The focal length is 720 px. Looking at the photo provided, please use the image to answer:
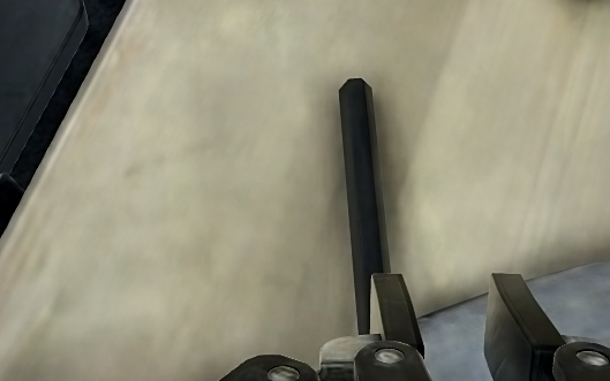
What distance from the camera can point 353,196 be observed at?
0.713 ft

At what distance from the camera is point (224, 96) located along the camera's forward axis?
9.34 inches

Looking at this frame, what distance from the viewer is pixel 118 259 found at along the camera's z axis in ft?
0.710

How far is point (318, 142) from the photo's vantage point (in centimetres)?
23.6

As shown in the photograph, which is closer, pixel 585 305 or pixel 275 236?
pixel 585 305

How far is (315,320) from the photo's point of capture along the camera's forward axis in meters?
0.218

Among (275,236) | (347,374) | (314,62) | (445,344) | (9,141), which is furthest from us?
(9,141)

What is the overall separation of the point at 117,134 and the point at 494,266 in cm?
12.8

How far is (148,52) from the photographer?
23.9 centimetres

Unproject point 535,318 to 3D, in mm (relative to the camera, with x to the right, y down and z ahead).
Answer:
(45, 25, 139)

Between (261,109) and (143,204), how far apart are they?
4.9 centimetres

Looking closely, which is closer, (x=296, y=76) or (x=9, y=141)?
(x=296, y=76)

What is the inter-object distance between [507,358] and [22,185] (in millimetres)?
1065

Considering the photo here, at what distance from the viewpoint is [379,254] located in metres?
0.207

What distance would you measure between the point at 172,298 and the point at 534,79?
145 millimetres

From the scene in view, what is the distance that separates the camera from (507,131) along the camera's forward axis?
24.6 cm

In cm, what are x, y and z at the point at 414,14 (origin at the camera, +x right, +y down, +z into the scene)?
(3.9, -6.2, 25.6)
